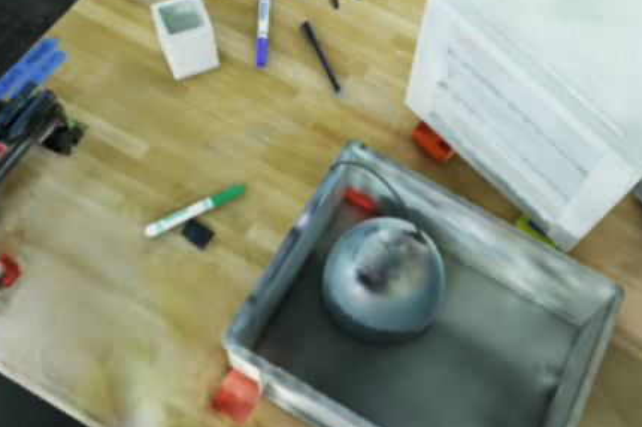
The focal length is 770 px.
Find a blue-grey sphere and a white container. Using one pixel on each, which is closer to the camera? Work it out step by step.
Blue-grey sphere: pixel (366, 285), depth ≈ 91.7 cm
White container: pixel (193, 53), depth ≈ 109.6 cm
Comparison: 91.7 < 109.6
Closer to the camera: blue-grey sphere
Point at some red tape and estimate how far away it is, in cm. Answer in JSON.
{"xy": [241, 403], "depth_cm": 92.8}
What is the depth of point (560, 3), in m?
0.90
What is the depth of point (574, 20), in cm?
89.0
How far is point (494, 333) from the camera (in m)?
1.00
